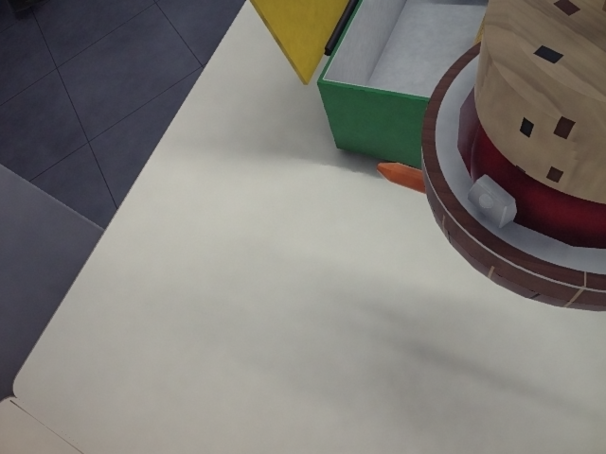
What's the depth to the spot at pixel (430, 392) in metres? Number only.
0.220
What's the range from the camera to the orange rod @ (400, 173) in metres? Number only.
0.148
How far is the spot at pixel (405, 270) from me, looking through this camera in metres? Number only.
0.249
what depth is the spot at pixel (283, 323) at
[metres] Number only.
0.254
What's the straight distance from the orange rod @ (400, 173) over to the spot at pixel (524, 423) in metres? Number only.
0.143
